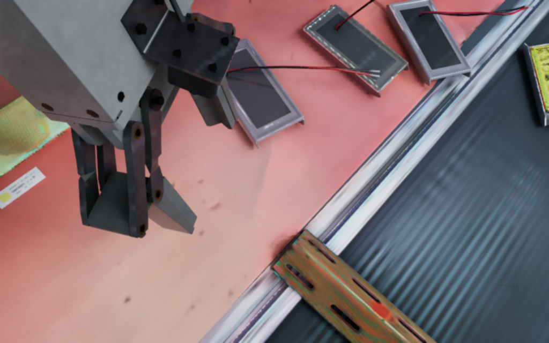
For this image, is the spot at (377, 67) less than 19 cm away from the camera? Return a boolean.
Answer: False
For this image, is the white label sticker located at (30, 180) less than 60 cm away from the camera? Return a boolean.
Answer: True
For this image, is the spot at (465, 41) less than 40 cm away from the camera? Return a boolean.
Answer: False
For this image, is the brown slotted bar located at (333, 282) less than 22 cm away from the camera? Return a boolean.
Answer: False
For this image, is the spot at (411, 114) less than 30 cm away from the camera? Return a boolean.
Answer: False
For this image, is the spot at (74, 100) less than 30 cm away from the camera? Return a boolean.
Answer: True
